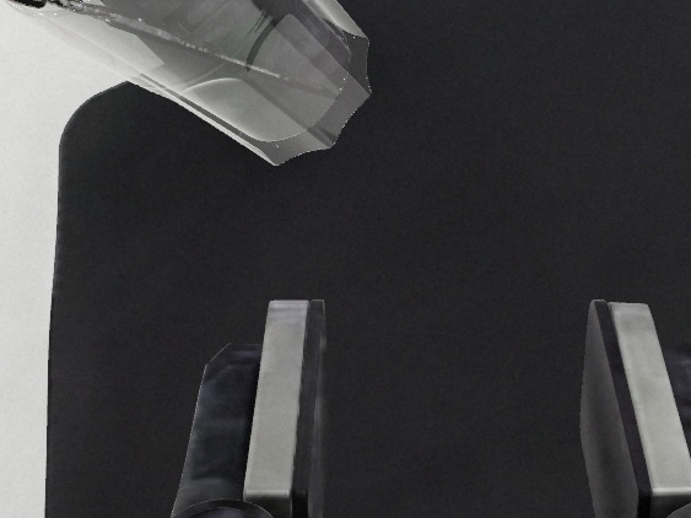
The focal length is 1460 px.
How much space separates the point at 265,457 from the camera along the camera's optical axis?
150mm

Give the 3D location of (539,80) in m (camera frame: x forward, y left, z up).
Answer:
(0.471, -0.063, 0.058)

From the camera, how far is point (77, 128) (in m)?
0.580

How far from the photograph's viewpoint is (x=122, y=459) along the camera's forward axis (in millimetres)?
501

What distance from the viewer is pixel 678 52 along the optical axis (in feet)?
1.468

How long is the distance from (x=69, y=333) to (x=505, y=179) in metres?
0.177

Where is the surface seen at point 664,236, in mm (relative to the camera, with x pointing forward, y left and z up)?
(425, -94, 7)

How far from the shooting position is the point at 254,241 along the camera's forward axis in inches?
19.98

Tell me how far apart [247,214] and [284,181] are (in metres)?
0.018

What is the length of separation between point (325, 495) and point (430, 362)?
5.2cm

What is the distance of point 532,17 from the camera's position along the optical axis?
0.483 meters

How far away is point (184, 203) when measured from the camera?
533mm

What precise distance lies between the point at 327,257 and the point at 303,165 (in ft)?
0.136

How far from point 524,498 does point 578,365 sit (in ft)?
0.136

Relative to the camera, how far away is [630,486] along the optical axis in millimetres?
149

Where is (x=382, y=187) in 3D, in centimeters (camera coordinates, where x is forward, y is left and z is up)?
(48.7, -1.2, 2.4)

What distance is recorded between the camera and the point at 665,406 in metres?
0.155
